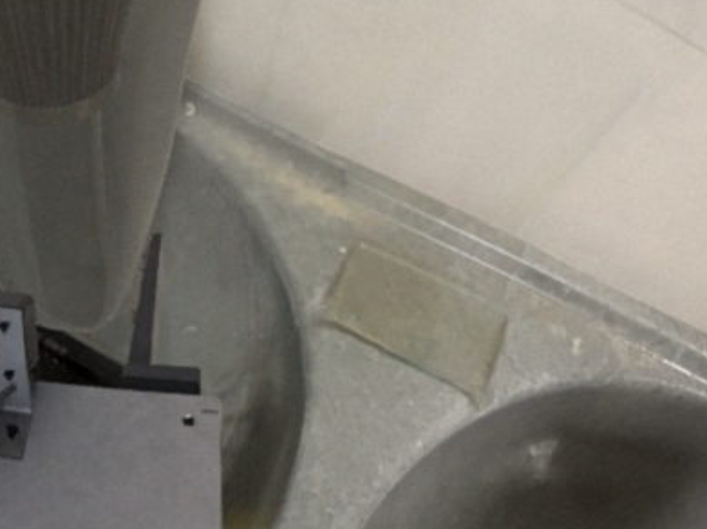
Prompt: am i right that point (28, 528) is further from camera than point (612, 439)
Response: no

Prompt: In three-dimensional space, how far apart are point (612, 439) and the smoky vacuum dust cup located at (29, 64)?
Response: 48.4 cm

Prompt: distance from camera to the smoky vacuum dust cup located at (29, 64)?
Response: 14.4 cm

